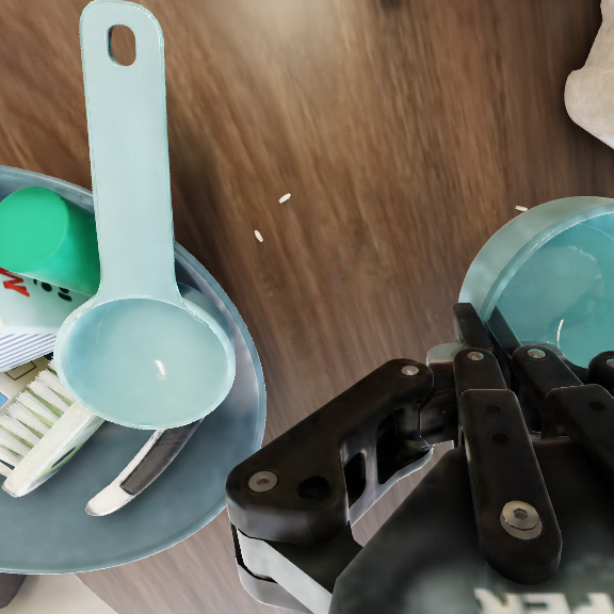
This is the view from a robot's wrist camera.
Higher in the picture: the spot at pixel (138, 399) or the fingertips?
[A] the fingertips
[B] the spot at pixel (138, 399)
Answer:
A
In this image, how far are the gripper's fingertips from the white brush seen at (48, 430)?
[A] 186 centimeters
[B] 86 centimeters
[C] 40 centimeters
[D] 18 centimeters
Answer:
D
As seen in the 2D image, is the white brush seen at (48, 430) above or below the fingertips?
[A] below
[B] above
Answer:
A
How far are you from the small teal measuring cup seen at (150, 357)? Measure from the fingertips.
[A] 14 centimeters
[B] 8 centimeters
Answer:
A
